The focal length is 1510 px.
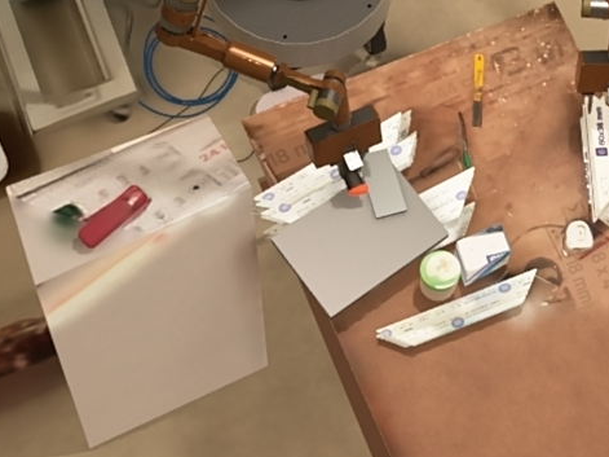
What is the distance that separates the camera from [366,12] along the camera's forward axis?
409.7cm

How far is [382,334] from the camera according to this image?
3.27m

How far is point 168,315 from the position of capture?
11.897 ft

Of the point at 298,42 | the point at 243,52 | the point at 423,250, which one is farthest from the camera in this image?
the point at 298,42

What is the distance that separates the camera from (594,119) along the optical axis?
331.8 cm

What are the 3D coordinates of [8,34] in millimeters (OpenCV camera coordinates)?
(-865, -567, 4440)

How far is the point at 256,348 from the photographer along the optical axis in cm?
393.4

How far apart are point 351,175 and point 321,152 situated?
0.451ft

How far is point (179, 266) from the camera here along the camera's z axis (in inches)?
136.55

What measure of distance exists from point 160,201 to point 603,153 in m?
0.98

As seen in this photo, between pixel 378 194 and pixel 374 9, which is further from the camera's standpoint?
pixel 374 9

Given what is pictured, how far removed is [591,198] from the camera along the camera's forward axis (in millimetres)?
3331

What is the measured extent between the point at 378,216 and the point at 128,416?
1.07m

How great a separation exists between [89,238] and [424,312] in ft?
2.43

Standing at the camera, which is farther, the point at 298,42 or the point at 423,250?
the point at 298,42

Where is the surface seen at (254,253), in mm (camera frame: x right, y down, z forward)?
(-118, 58, 3549)

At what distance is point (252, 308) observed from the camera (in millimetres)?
3757
